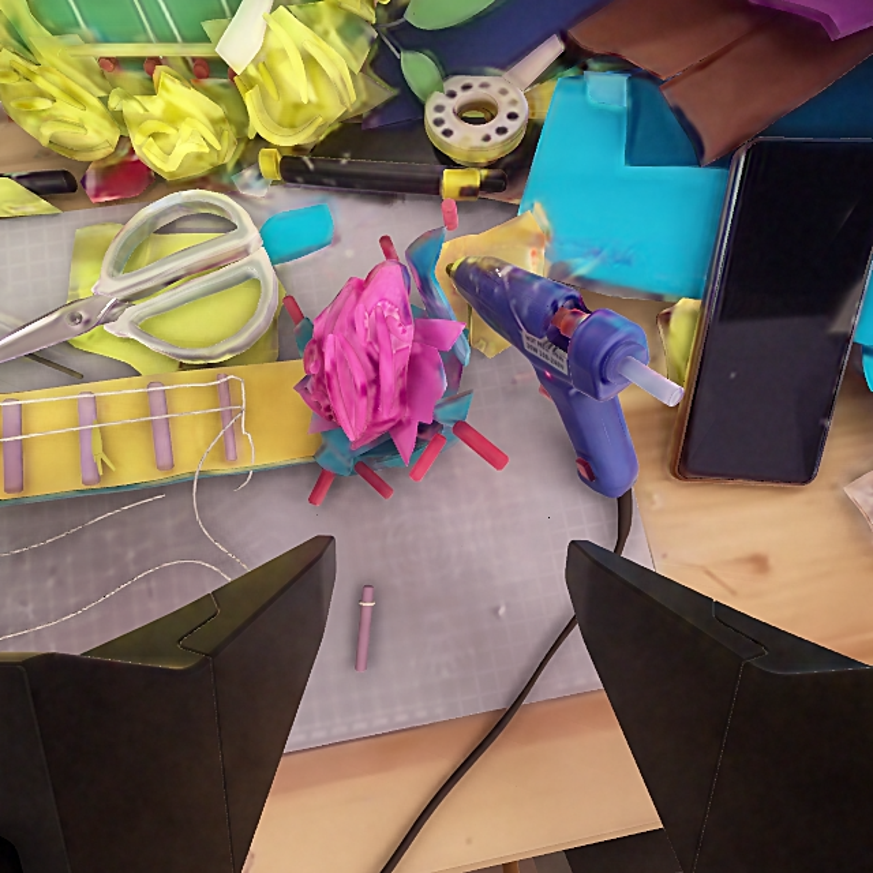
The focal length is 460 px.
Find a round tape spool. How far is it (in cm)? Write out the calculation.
Location: (490, 94)
Opposite edges: (424, 117), (527, 120)
Apparent span = sqrt((527 - 424)^2 + (120 - 117)^2) = 103 px
True span: about 5.4 cm
Distance from the camera = focal length * true span / apparent span = 460 * 5.4 / 103 = 24.1 cm
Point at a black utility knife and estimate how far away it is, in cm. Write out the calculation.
Location: (313, 172)
Opposite edges: (259, 164), (505, 187)
Apparent span = sqrt((505 - 259)^2 + (187 - 164)^2) = 247 px
True span: about 13.5 cm
Distance from the camera = focal length * true span / apparent span = 460 * 13.5 / 247 = 25.1 cm
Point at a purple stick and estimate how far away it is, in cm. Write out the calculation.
Location: (364, 633)
Opposite edges: (362, 672), (368, 585)
Apparent span = sqrt((368 - 362)^2 + (672 - 585)^2) = 87 px
True span: about 4.1 cm
Distance from the camera = focal length * true span / apparent span = 460 * 4.1 / 87 = 21.7 cm
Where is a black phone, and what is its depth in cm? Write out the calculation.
Location: (771, 418)
Opposite edges: (743, 484), (818, 137)
Apparent span = sqrt((818 - 743)^2 + (484 - 137)^2) = 355 px
True span: about 16.5 cm
Distance from the camera = focal length * true span / apparent span = 460 * 16.5 / 355 = 21.4 cm
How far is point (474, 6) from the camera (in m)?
0.219
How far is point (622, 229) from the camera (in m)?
0.233
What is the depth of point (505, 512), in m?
0.239
